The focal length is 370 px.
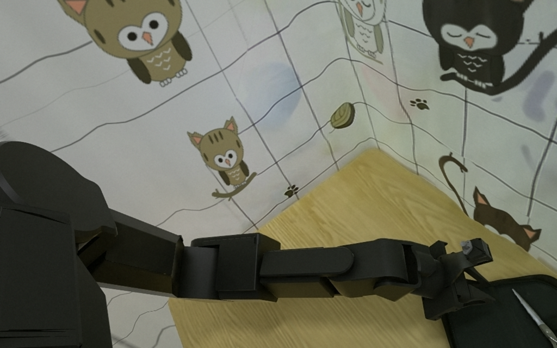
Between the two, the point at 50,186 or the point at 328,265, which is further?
the point at 328,265

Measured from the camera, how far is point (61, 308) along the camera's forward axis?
0.150 meters

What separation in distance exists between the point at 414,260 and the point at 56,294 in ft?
1.535

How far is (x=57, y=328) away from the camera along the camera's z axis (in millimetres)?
142

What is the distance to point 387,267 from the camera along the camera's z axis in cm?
49.7

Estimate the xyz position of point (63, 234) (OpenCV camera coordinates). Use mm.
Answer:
(-108, 31, 184)

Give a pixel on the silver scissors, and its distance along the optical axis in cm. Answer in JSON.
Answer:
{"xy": [554, 341], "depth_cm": 52.5}

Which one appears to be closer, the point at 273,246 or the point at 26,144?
the point at 26,144

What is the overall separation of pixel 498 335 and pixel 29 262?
2.093ft

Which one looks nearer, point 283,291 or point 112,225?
point 112,225

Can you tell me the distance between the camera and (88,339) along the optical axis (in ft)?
0.880

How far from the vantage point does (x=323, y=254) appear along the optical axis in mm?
540

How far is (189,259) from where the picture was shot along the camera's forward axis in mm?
624

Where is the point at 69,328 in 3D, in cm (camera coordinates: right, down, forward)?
(-8.3, 6.2, 14.6)

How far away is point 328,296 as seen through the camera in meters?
0.563

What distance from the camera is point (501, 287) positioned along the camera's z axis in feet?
1.987

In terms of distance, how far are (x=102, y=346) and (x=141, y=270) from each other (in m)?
0.175

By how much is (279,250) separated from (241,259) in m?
0.064
